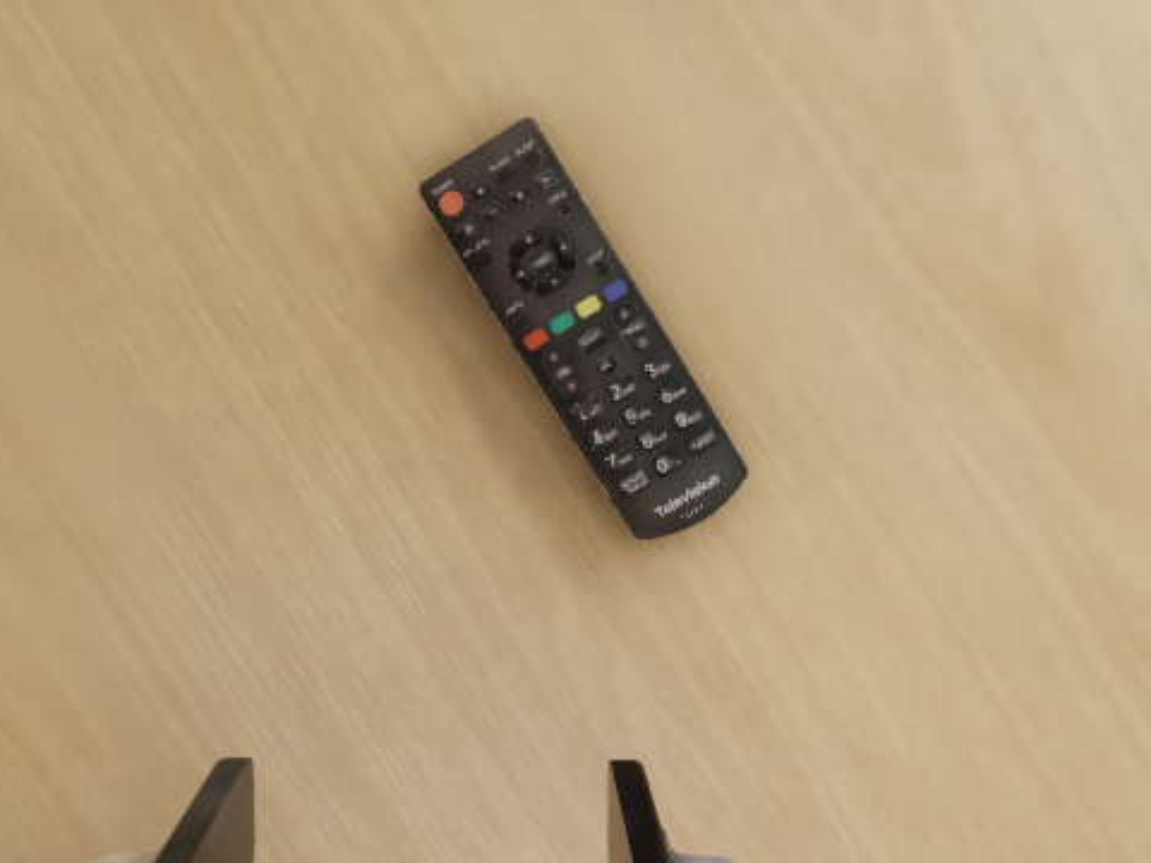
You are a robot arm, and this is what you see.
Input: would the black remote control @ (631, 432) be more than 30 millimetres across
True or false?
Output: True
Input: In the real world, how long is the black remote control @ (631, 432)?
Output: 160 millimetres
